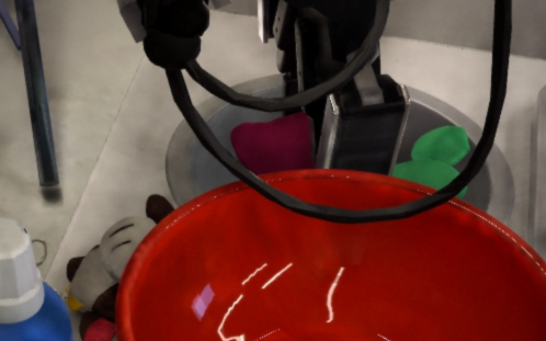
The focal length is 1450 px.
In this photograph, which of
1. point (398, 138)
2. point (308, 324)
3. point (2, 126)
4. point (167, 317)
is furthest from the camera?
point (2, 126)

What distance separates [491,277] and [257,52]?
26.1 cm

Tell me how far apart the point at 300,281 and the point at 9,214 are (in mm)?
784

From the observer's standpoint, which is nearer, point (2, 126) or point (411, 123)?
point (411, 123)

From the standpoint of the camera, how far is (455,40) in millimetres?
783

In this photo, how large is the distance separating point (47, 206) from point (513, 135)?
683 millimetres

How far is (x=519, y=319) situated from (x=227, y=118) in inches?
9.54

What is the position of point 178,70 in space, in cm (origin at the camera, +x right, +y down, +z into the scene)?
(-3.4, -3.5, 51.5)

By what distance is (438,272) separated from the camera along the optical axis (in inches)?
21.96

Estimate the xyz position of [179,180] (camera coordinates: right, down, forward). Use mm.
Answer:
(-43, 5, 673)

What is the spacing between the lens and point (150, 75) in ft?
2.431

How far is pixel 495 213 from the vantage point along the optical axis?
671 mm

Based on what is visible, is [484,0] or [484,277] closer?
[484,277]

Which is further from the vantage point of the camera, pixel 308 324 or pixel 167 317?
pixel 308 324

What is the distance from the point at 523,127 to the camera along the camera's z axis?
0.729m

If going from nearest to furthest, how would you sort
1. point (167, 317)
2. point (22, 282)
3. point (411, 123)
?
1. point (22, 282)
2. point (167, 317)
3. point (411, 123)

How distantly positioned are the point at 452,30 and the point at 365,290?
25.2 cm

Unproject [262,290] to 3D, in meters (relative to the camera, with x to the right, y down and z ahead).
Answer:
(-0.004, 0.046, 0.561)

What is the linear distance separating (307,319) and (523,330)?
86 mm

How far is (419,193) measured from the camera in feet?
1.824

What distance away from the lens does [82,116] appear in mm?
1433

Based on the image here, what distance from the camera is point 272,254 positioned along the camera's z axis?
0.562m

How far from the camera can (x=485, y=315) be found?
0.544 metres
